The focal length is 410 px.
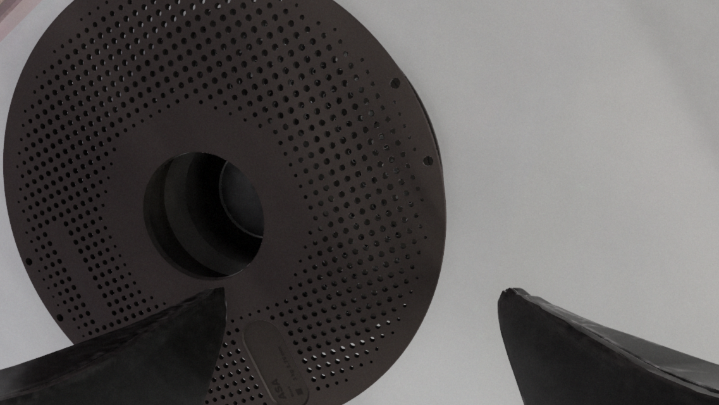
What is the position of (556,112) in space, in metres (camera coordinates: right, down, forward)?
(0.096, -0.044, 0.199)

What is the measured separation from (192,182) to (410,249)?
0.449 feet

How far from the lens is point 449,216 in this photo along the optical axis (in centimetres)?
21.9

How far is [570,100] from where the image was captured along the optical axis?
197mm

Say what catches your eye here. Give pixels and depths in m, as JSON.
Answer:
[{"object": "dark grey spool", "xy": [191, 142], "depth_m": 0.165}]

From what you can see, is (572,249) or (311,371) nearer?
(311,371)

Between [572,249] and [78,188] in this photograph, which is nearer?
[78,188]

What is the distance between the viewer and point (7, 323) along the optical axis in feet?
0.96

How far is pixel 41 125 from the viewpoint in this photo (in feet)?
0.58

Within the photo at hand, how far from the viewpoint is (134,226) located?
0.18 m

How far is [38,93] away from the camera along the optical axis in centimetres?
17.4

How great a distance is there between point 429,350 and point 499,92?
14.7 centimetres

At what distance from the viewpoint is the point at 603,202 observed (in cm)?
20.3

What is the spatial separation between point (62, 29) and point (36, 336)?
0.774 ft

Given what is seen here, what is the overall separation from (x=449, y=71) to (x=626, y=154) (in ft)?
0.31

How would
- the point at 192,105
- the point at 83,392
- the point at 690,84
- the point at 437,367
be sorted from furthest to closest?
the point at 437,367
the point at 690,84
the point at 192,105
the point at 83,392

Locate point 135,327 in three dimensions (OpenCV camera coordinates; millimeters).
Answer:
(-48, 27, 87)

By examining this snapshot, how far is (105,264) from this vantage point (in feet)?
0.61
